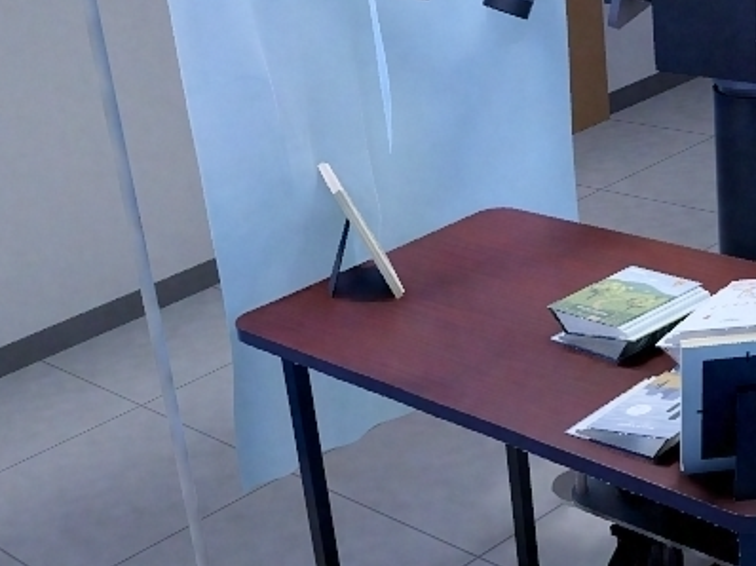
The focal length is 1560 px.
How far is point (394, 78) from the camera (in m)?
2.588
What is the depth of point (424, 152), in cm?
267.2
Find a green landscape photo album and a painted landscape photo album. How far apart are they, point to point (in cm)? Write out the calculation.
Green landscape photo album: at (618, 302), depth ≈ 219.5 cm
Painted landscape photo album: at (650, 428), depth ≈ 190.3 cm
Difference across the image ≈ 16.4 cm
Depth difference = 219.5 - 190.3 = 29.2 cm
Straight-line distance = sqrt(difference across the image^2 + depth difference^2) = sqrt(16.4^2 + 29.2^2) = 33.5 cm
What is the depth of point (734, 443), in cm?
182.5
